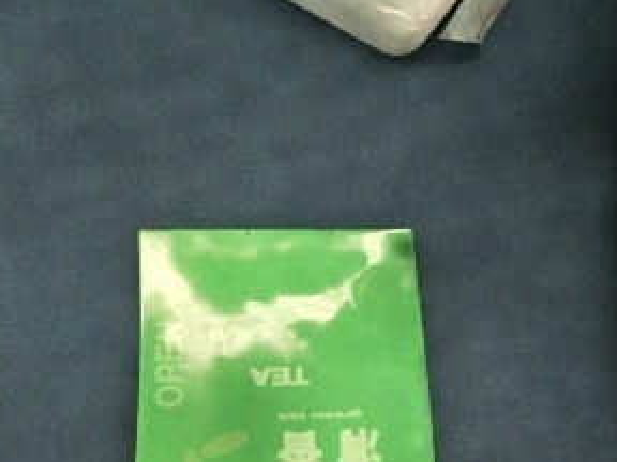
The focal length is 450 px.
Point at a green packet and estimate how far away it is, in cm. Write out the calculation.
Location: (292, 336)
Edge pixels: (139, 402), (430, 402)
Span in the image = 430 - 139 = 291 px
Physical span: about 8.4 cm
Depth = focal length * physical span / span in the image = 450 * 8.4 / 291 = 13.0 cm
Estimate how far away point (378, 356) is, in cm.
13.1
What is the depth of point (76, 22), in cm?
15.4
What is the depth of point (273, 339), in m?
0.130
